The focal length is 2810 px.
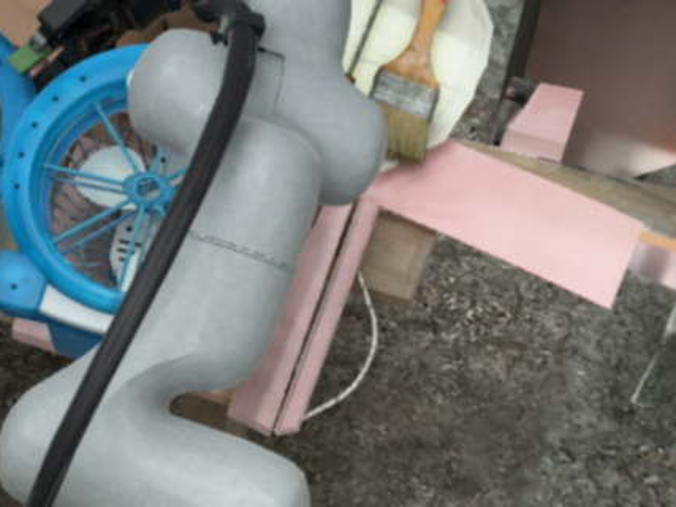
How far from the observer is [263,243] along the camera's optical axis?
2.228 metres

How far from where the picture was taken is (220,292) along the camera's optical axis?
7.277ft

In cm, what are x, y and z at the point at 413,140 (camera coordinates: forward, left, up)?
(282.0, -7.6, 11.4)

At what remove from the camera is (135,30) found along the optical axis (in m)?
2.862

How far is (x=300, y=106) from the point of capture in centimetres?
232.3

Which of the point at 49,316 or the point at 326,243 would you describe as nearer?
the point at 49,316

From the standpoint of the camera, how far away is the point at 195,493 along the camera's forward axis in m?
2.198

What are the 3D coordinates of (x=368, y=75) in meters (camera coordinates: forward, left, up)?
(2.850, -0.031, 0.181)

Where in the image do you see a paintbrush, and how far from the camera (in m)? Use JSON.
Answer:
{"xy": [402, 102], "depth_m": 2.830}

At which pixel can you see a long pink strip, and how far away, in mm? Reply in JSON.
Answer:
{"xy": [605, 236], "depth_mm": 2841}

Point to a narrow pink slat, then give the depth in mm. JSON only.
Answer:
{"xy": [334, 297], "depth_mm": 2749}

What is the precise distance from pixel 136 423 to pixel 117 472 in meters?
0.042

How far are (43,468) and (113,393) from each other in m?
0.110

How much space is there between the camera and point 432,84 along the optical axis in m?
2.845

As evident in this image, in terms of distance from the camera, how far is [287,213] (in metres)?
2.238

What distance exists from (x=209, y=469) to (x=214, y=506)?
0.029 metres

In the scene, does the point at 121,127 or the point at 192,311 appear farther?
the point at 121,127

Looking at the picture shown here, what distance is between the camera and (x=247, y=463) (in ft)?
7.261

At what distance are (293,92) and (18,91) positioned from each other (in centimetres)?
49.0

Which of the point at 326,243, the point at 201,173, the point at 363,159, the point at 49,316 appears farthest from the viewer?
the point at 326,243
